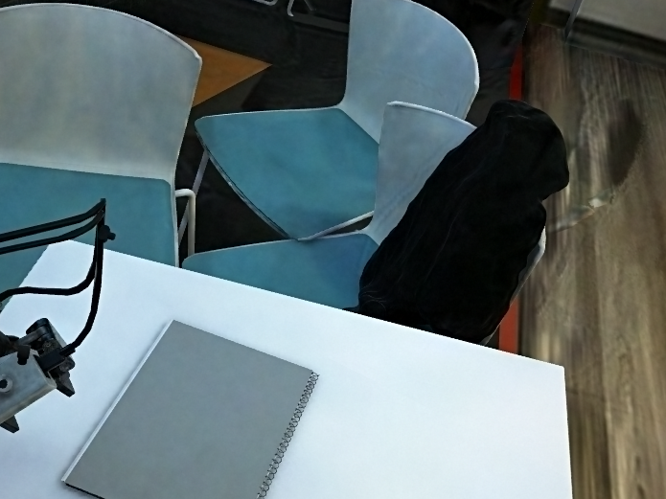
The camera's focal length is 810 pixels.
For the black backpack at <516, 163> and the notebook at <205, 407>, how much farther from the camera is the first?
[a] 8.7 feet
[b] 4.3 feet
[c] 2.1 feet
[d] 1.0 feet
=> [d] 1.0 feet
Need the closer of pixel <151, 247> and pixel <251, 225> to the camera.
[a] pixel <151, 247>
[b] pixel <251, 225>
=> [a] pixel <151, 247>
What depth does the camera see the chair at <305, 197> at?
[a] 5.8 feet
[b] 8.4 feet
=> [a] 5.8 feet
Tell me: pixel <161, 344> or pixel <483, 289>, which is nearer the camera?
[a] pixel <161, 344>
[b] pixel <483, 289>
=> [a] pixel <161, 344>
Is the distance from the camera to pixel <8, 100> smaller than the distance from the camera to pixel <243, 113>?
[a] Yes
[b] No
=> [a] Yes
